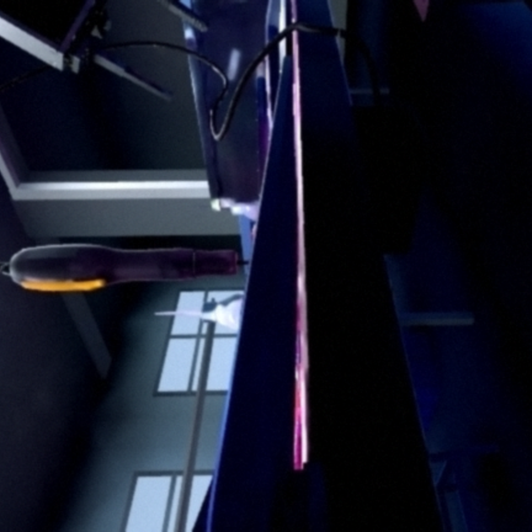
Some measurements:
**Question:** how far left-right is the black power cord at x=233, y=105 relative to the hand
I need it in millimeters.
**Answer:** left 51 mm

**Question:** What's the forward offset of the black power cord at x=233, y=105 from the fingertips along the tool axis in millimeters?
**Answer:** 323 mm

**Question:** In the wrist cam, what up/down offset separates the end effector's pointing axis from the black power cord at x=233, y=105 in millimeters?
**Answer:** up 122 mm

